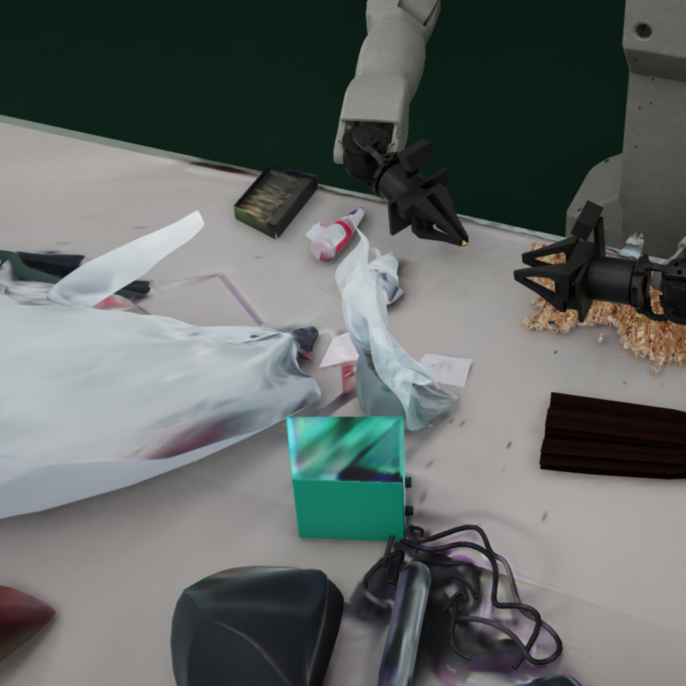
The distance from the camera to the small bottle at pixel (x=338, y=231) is 1.85m.
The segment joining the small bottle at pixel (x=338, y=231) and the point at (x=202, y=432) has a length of 0.47m.
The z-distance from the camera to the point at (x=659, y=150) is 2.13m.
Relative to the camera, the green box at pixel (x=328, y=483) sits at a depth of 1.41m.
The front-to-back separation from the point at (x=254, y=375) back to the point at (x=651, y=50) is 0.37m.
